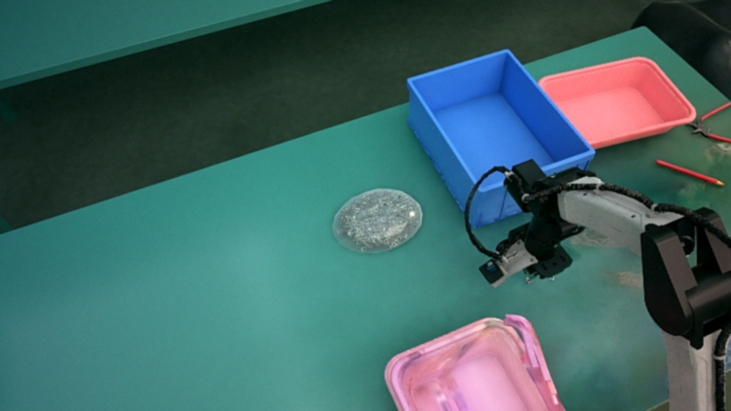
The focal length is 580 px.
The red-handled pliers near (700, 125) are at a depth of 130.5 cm.
In camera coordinates, the point at (589, 323) has a depth of 104.4 cm.
The red pencil near (661, 163) lies at roughly 124.6 cm from the camera.
The photo places the point at (508, 310) at a depth of 106.5 cm.
The depth of the point at (291, 133) minus the depth of the point at (274, 245) comes out to 114.3 cm.
Between the point at (409, 408) and the point at (255, 133), the nearer to the camera turns out to be the point at (409, 408).
The estimated distance from the red pencil near (661, 163) to the red-handled pliers near (700, 125) is 15.8 cm.
The distance from the camera to the point at (102, 390) is 100.4 cm.
